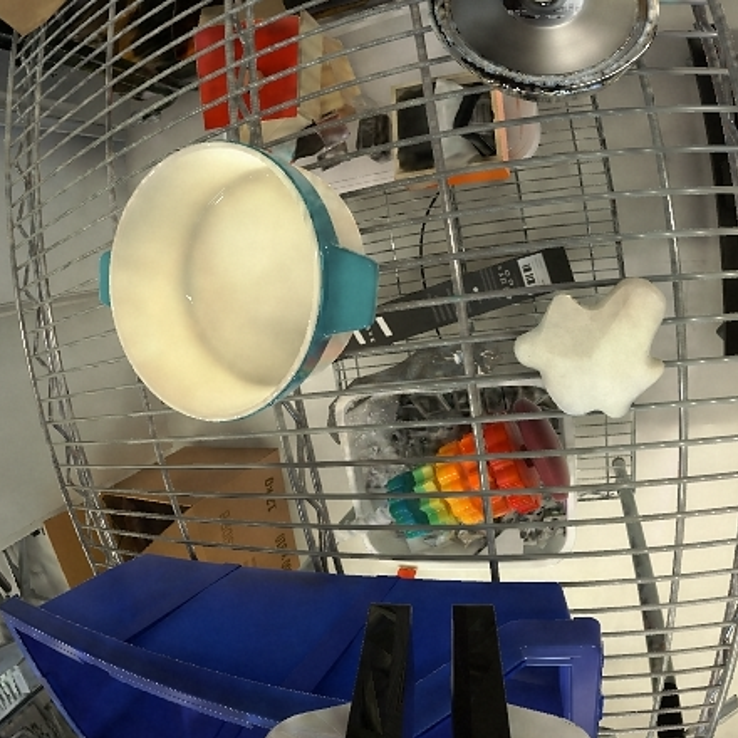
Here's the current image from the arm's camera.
left/right shift for pixel (525,670) (metres; positive means right) ... 0.06
fingertip approach offset of pixel (435,151) (metres) ... 0.16
EE vertical move in image to aim at pixel (435,151) ... up
